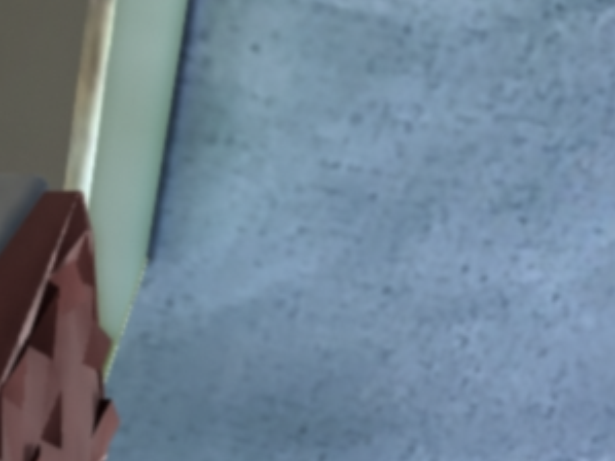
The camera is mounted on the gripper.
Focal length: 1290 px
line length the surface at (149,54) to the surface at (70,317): 0.082 m
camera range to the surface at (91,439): 0.072 m
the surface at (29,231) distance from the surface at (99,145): 0.052 m
